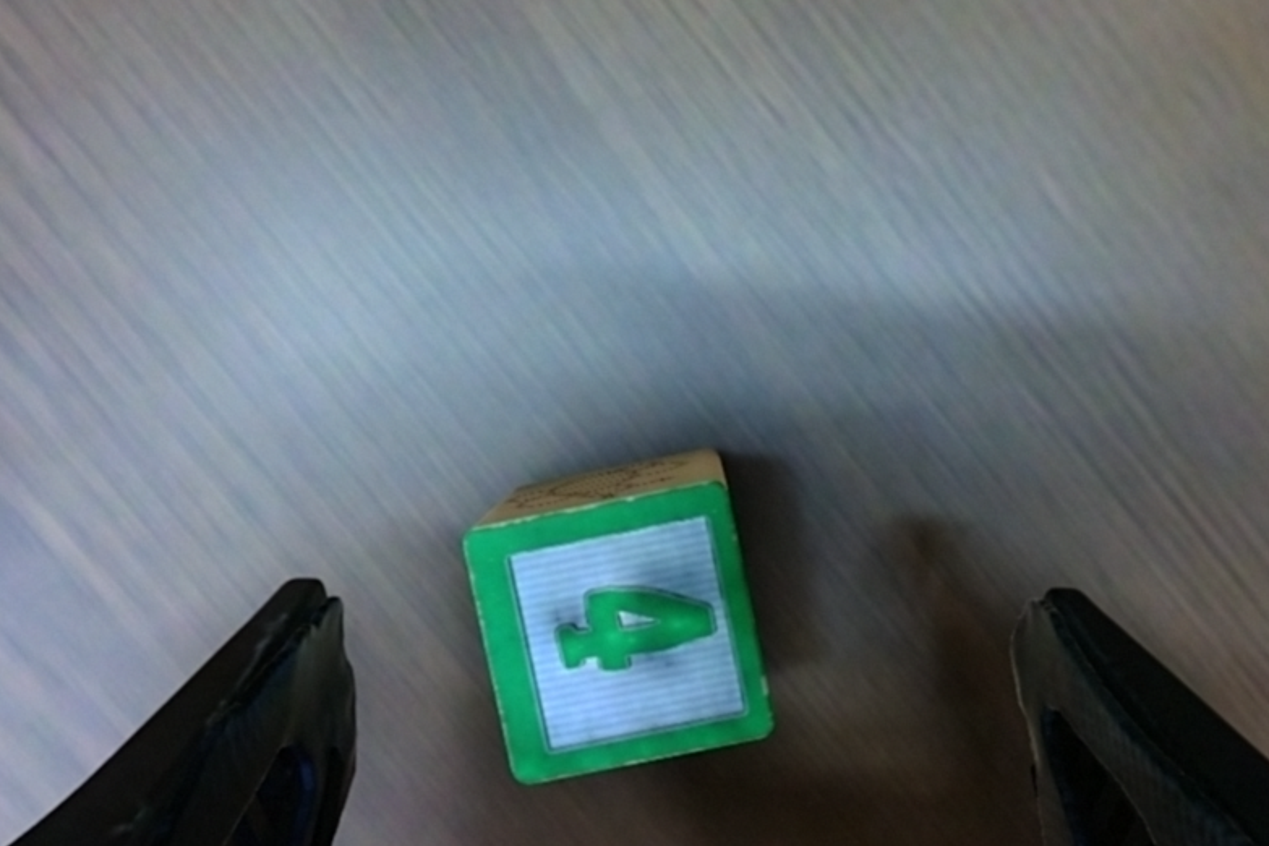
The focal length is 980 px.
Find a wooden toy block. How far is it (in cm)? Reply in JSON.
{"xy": [626, 645], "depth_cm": 10.7}
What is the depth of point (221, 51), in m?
0.134
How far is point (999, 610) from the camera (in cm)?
13.8
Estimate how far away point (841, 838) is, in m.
0.139
